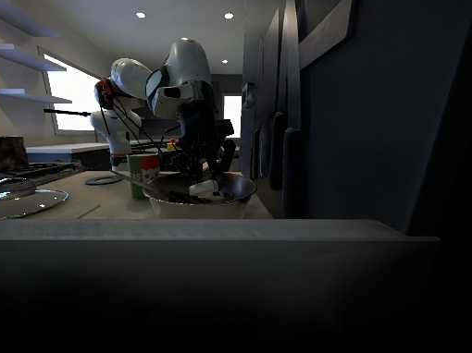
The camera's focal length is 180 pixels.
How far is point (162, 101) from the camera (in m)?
0.326
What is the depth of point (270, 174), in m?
0.310
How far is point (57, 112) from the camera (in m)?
1.242
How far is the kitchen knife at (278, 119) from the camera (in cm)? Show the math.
True span ≈ 27.3 cm
Edge pixels: (273, 190), (286, 12)
Apparent span = √((286 − 273)² + (190 − 12)²) = 178 px
Distance from the camera = focal length × true span ÷ apparent span = 180 × 27.3 ÷ 178 = 27.6 cm
